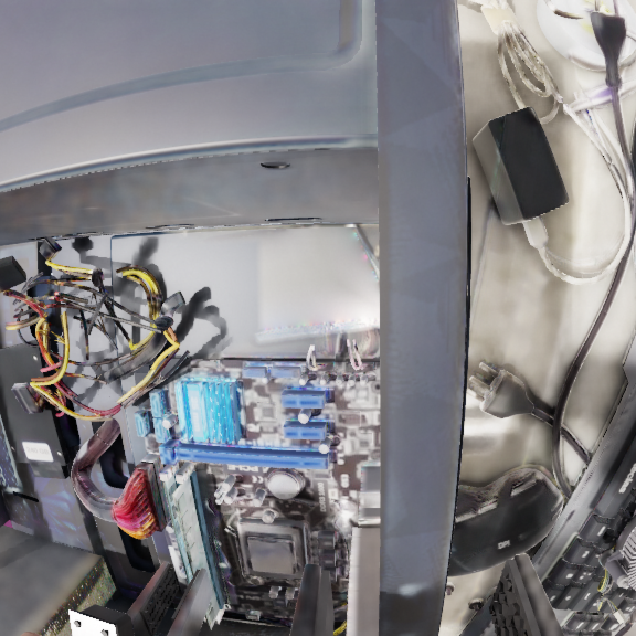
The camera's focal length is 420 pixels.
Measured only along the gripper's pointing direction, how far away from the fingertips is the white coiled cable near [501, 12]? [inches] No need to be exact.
8
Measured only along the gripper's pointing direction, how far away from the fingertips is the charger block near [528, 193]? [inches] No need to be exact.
6
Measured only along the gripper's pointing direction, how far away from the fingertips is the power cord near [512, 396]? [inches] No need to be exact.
7
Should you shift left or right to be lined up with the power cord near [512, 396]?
right
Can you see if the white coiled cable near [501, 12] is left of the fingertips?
No.
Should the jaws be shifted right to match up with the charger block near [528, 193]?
Yes.
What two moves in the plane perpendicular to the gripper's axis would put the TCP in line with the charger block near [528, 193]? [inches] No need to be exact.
3 right; 4 up
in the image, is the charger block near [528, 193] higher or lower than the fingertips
Higher.
